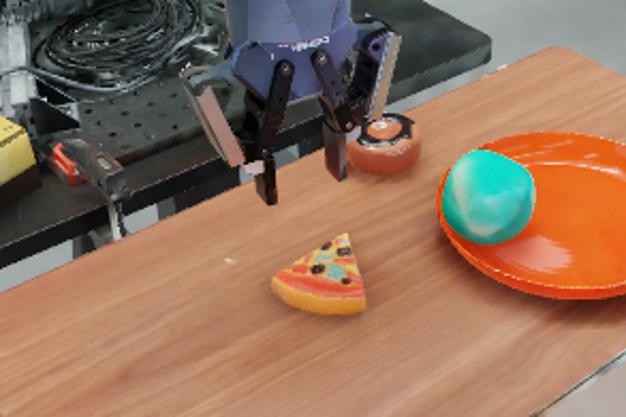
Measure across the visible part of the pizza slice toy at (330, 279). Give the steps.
True size ~ 5.6 cm
Opposite edges: (280, 297), (358, 270)
Apparent size = sqrt((358 - 280)**2 + (297 - 270)**2) = 83 px
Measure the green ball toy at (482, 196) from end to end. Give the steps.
True size ~ 6.3 cm
Opposite edges: (444, 184), (531, 213)
Apparent size = sqrt((531 - 444)**2 + (213 - 184)**2) = 92 px
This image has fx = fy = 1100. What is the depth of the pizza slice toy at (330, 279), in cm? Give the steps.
Depth = focal length * true size / apparent size = 1100 * 5.6 / 83 = 74.2 cm
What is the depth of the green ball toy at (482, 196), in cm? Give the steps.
Depth = focal length * true size / apparent size = 1100 * 6.3 / 92 = 75.3 cm
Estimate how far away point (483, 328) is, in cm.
71.6
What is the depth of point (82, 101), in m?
1.041
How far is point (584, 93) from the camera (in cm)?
94.9
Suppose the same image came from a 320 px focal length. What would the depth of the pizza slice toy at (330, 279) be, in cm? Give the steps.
Depth = focal length * true size / apparent size = 320 * 5.6 / 83 = 21.6 cm
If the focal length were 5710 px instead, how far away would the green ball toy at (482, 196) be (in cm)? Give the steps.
Depth = focal length * true size / apparent size = 5710 * 6.3 / 92 = 391.0 cm
